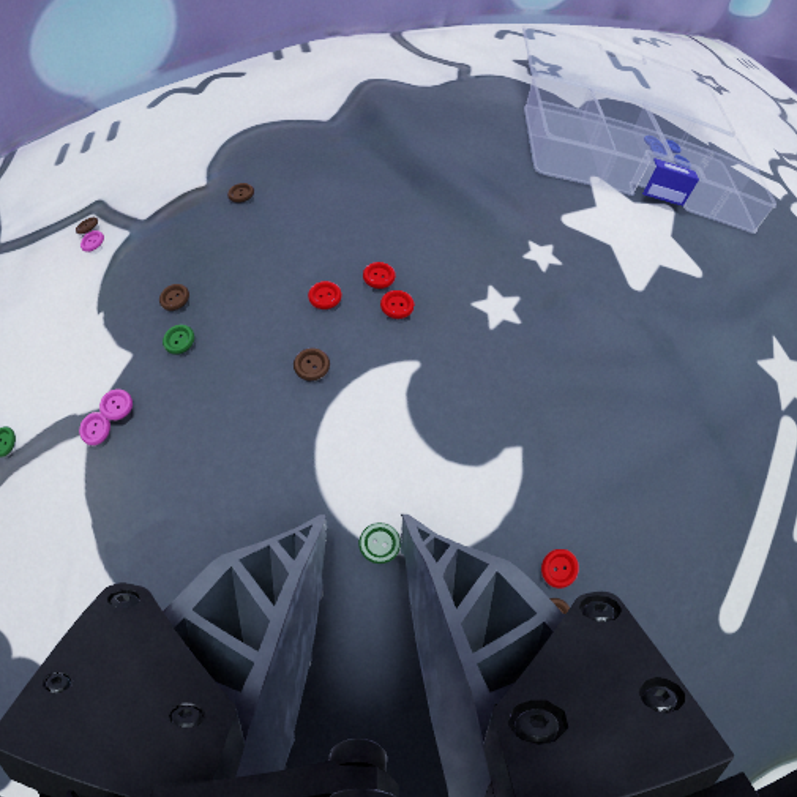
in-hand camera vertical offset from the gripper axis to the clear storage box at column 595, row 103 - 16.3 cm up
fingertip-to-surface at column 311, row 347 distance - 6.3 cm
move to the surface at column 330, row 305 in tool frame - 1.1 cm to the left / 5.8 cm up / 5.0 cm forward
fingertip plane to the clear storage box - 10.9 cm
